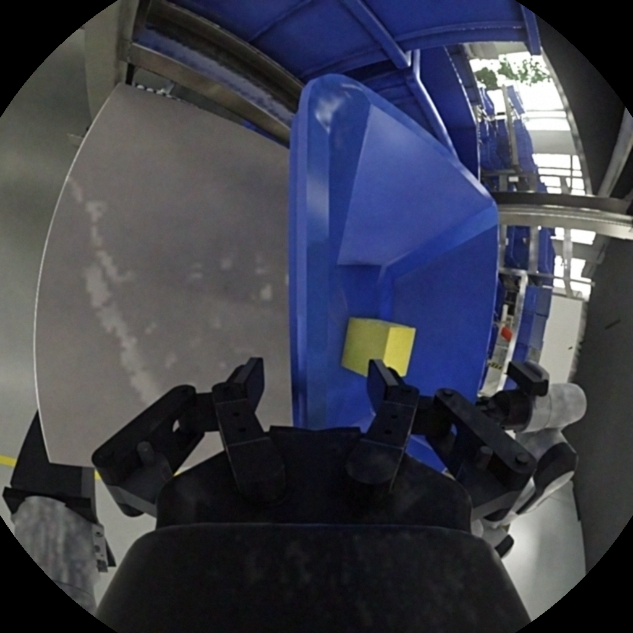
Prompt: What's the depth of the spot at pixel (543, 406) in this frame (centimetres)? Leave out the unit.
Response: 29.6

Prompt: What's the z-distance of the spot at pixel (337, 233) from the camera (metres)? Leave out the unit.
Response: 0.213

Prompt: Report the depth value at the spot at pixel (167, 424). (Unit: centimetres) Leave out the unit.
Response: 7.7

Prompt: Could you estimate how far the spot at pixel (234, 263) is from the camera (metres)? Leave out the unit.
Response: 0.333

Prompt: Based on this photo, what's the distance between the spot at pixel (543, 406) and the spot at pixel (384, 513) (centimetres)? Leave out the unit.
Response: 45.7

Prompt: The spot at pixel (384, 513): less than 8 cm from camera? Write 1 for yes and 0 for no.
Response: 1

